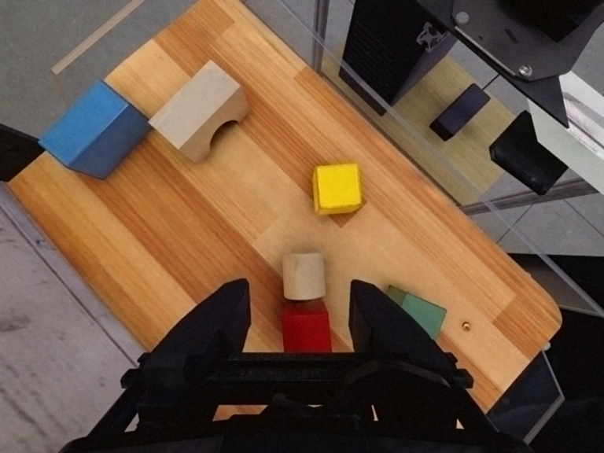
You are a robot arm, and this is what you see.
1. Camera distance of the natural wood cylinder at (307, 284), in inches?
5.6
2. Please compute the straight-line distance between the yellow cube at (343, 184) and the natural wood arch block at (200, 118). Use inches.
4.2
3. The spot at (276, 97) — depth, in inches?
7.2
4. How far does the natural wood arch block at (200, 118) lie from the point of view of this shot, in inches?
5.9
5. Depth estimate for the yellow cube at (343, 184), please. Use inches.
5.7
6. Quick one: depth of the blue block at (104, 134), in inches?
6.0
